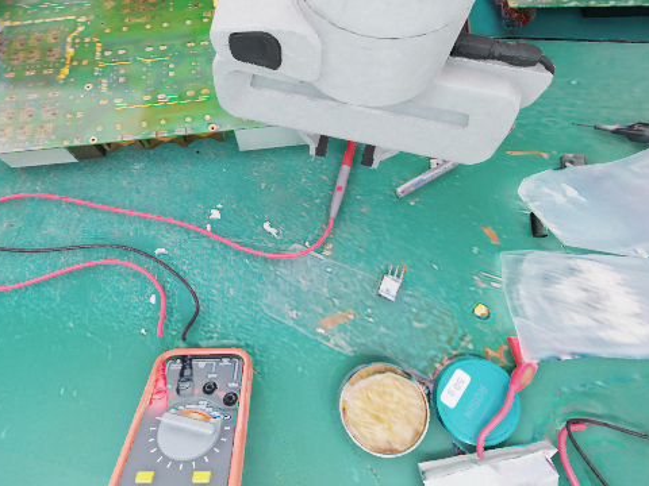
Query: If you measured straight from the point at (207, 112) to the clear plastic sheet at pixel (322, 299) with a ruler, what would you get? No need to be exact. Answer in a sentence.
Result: Measured in 3D, the distance from the point at (207, 112) to the clear plastic sheet at pixel (322, 299) is 0.20 meters.
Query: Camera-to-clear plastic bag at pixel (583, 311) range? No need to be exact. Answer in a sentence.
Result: The clear plastic bag at pixel (583, 311) lies at roughly 0.33 meters from the camera.
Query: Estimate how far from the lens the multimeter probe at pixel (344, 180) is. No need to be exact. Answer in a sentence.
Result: In camera coordinates, the multimeter probe at pixel (344, 180) has a depth of 0.36 meters.
